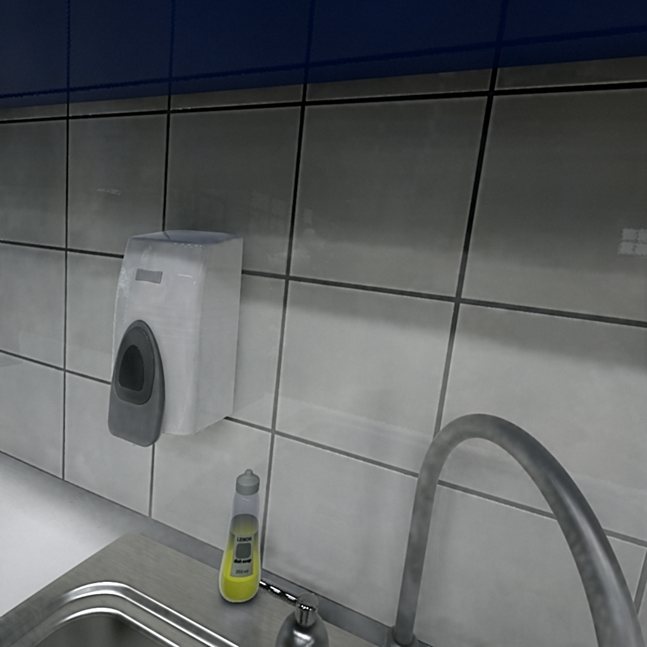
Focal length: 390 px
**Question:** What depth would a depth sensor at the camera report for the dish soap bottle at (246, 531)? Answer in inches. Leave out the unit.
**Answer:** 18.5

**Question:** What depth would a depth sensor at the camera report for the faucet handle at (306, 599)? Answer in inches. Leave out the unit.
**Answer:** 16.3

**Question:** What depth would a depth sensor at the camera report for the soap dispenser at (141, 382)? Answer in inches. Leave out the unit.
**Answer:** 17.2

